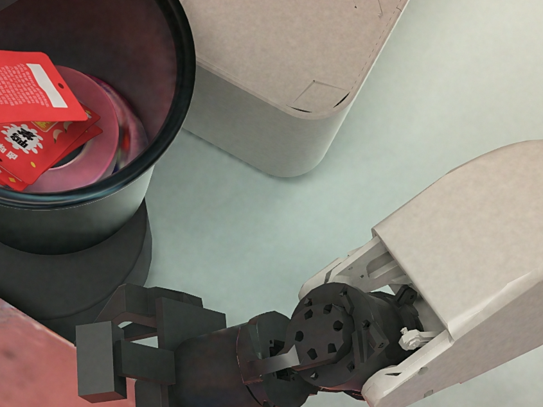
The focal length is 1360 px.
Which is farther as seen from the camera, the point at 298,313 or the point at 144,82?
the point at 144,82

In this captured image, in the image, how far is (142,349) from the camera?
813 mm

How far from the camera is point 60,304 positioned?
1340 millimetres

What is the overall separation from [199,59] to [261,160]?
0.598ft

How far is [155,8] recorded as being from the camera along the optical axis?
117.2cm

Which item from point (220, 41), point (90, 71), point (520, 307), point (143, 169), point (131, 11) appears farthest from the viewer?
point (90, 71)

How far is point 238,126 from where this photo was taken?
4.565 feet

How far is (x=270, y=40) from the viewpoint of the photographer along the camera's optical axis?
131.3 centimetres

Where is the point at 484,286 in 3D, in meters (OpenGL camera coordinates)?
(0.119, -0.047, -0.766)

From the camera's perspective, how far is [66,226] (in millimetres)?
1232

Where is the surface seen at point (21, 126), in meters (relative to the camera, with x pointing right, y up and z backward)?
(-0.220, 0.068, -1.202)

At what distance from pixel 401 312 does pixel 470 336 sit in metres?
0.049

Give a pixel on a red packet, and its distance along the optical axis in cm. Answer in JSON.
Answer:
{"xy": [0, 97], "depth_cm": 99.3}

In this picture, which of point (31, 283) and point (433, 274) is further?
point (31, 283)

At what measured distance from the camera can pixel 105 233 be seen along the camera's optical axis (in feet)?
4.352

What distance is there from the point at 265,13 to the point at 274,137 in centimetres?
12.8

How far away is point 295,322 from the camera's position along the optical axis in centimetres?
79.1

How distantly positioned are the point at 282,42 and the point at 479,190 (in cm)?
55.0
